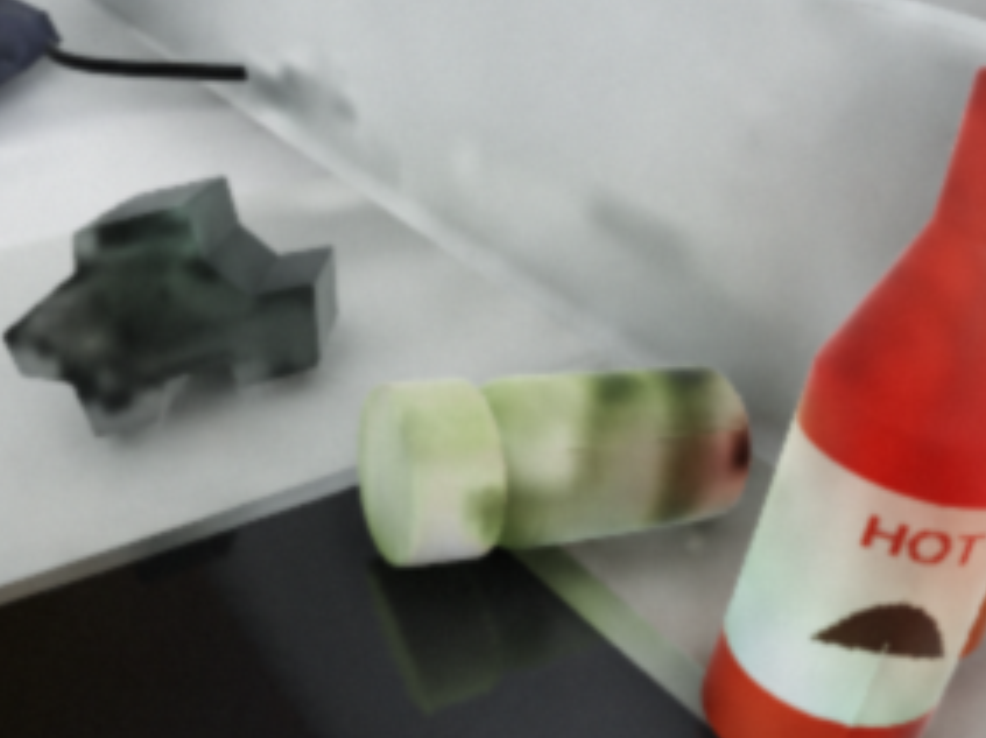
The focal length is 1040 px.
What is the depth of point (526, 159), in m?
0.281
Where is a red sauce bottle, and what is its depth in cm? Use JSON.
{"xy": [847, 596], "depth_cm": 13.1}
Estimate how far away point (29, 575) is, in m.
0.170
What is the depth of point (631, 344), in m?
0.264
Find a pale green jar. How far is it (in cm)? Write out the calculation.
Position in the image: (578, 449)
Edge pixels: (360, 476), (751, 452)
Apparent size = √((751 − 360)² + (476 − 452)²) = 392 px
True size ≈ 7.1 cm
Depth = focal length × true size / apparent size = 1040 × 7.1 / 392 = 18.8 cm
